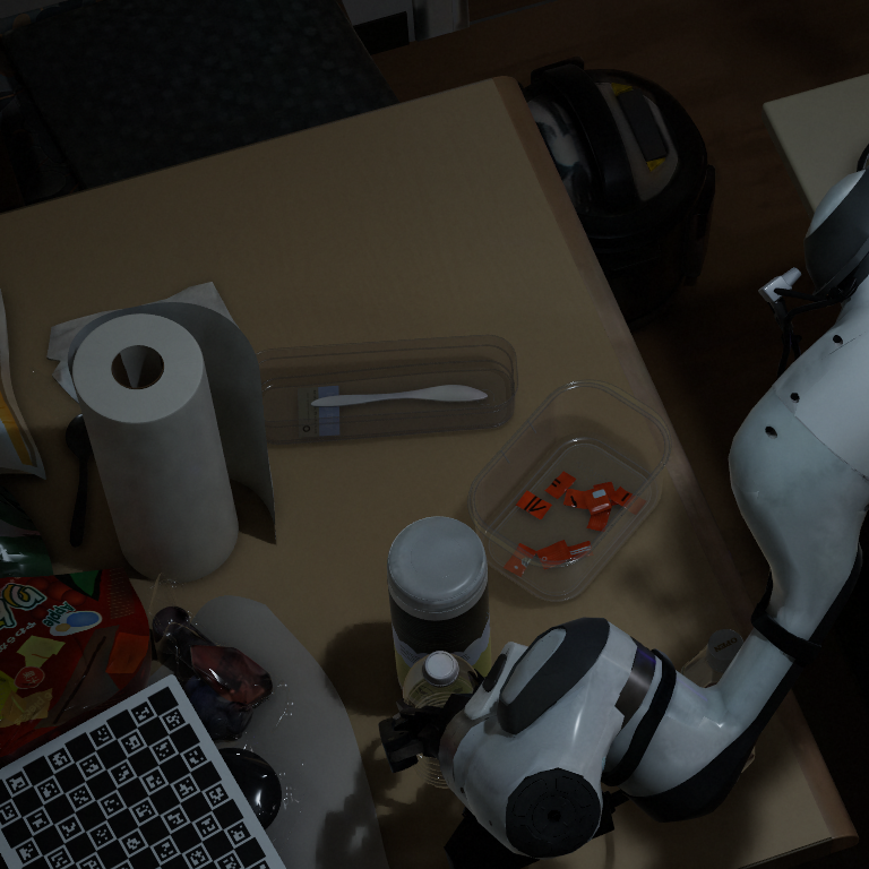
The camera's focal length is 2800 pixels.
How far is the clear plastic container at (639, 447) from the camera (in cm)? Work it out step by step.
Real span ≈ 20.2 cm
Edges: (497, 571), (642, 401)
Span in the image = √((642 - 497)² + (571 - 401)²) = 223 px
Depth = focal length · real span / span in the image = 2800 · 20.2 / 223 = 253.6 cm
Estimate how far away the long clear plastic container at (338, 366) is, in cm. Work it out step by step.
Real span ≈ 9.1 cm
Edges: (385, 340), (392, 436)
Span in the image = √((392 - 385)² + (436 - 340)²) = 96 px
Depth = focal length · real span / span in the image = 2800 · 9.1 / 96 = 265.4 cm
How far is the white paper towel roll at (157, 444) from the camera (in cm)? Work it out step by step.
Real span ≈ 15.2 cm
Edges: (96, 462), (263, 414)
Span in the image = √((263 - 96)² + (462 - 414)²) = 174 px
Depth = focal length · real span / span in the image = 2800 · 15.2 / 174 = 244.6 cm
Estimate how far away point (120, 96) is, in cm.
319.7
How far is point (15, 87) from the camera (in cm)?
323.4
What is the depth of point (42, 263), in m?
2.73
